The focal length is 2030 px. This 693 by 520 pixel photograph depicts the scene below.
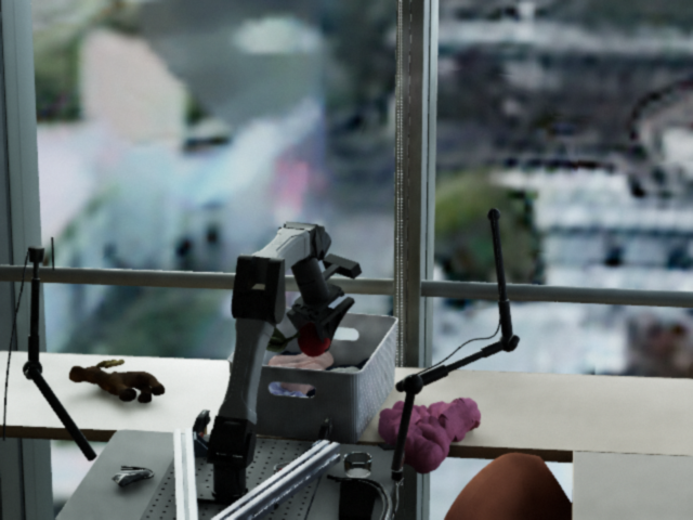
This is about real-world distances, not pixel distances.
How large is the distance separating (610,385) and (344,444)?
2.329ft

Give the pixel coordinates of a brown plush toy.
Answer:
(112,382)

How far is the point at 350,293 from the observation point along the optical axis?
4676 mm

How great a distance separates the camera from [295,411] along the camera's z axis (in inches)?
165.28

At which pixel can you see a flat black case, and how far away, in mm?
(358, 503), 3847 mm

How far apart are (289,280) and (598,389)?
0.752m

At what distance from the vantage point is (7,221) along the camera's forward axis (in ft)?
15.891

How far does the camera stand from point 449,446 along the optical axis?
13.754ft

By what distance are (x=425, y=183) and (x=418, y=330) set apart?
339 millimetres

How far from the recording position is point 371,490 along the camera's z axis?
3.904 meters

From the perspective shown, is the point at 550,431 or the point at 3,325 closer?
the point at 550,431

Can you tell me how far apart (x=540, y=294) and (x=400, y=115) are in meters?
0.525

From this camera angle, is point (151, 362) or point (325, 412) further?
point (151, 362)

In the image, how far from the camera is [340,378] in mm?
4149

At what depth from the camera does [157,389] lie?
14.428 ft

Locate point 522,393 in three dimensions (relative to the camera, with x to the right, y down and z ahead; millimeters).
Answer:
(388, 295, 4477)

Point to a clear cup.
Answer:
(363, 464)

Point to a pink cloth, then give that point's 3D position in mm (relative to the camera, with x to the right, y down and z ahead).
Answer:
[433, 449], at (177, 383, 4118)

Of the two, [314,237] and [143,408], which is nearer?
[314,237]

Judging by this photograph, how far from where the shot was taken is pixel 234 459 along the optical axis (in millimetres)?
3849

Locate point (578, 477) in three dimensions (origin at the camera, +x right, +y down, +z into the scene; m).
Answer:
(0.462, 0.432, 4.034)
